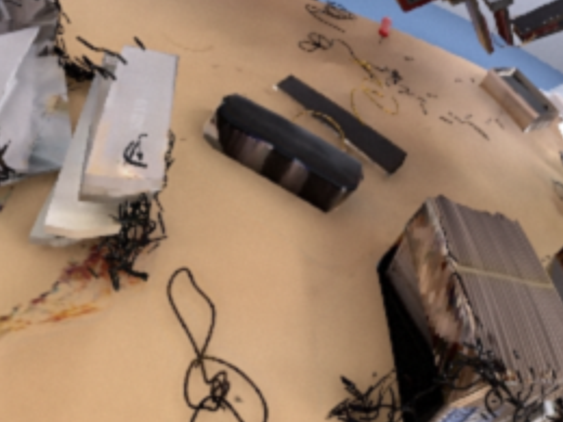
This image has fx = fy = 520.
Estimate the distance from the camera to pixel (208, 336). Roughly is fine. 26 cm
Estimate depth: pixel (213, 152). Roughly is fine. 36 cm
Depth check: which is nearer the camera, pixel (211, 371) or pixel (360, 364)? pixel (211, 371)
Work out how far pixel (551, 107) is from the camera's viewpoint. Roughly is fine. 70 cm
Can you estimate how far pixel (360, 364) is from pixel (386, 295)? Roughly is fine. 6 cm
What is the depth value of pixel (386, 295)? Roughly is fine. 33 cm
From the camera, how far is pixel (152, 219)? Roughly is fine. 30 cm
